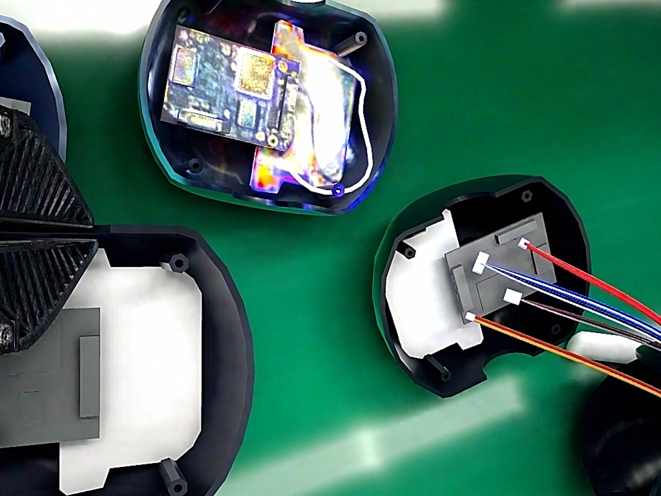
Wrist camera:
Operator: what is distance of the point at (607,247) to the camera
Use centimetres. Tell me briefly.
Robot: It's roughly 41.7 cm from the lens.
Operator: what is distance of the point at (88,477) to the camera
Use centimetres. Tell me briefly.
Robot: It's roughly 20.6 cm from the lens.
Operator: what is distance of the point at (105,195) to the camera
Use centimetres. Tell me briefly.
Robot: It's roughly 28.5 cm from the lens.
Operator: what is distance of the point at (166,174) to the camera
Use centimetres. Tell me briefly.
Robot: It's roughly 25.5 cm from the lens.
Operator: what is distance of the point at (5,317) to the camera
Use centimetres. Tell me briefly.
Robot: It's roughly 14.4 cm from the lens.
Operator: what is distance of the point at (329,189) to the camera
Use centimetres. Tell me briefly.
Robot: It's roughly 28.5 cm from the lens.
